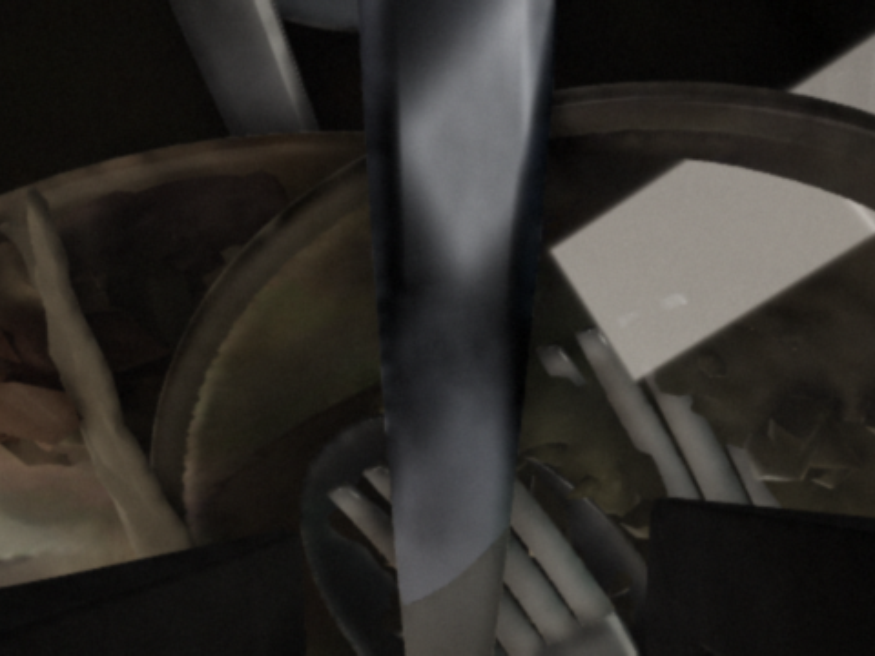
### if the hand moves 2 centimetres straight ahead, does it still fall short of the spot at pixel x=445, y=545
True or false?
False.

### Along the approach axis only, how far from the fingertips to the spot at pixel x=493, y=469 (cm)? Just the number.
0.5

### how much do i slide the jaws over and up or down so they're lined up on the spot at pixel x=445, y=542
(Unit: cm)
left by 0.3; up by 0.1

